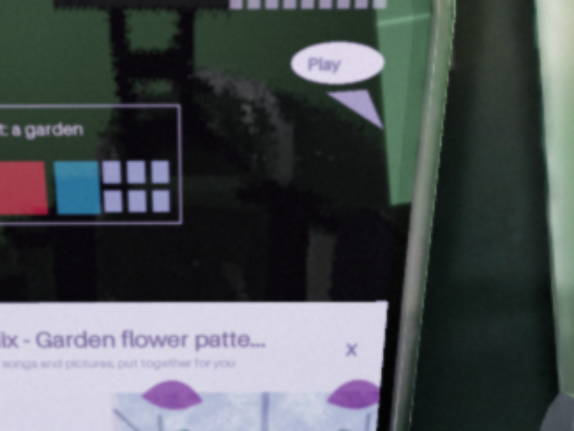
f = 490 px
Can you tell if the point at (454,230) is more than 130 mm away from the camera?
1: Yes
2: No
2
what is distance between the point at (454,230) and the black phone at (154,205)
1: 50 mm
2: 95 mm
1
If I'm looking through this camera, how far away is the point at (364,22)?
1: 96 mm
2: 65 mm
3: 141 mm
2
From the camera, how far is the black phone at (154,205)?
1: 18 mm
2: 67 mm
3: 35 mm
2
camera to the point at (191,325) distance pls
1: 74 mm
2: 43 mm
1
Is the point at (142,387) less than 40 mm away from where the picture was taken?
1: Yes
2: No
2
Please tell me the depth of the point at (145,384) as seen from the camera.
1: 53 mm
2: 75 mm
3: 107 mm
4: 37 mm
2
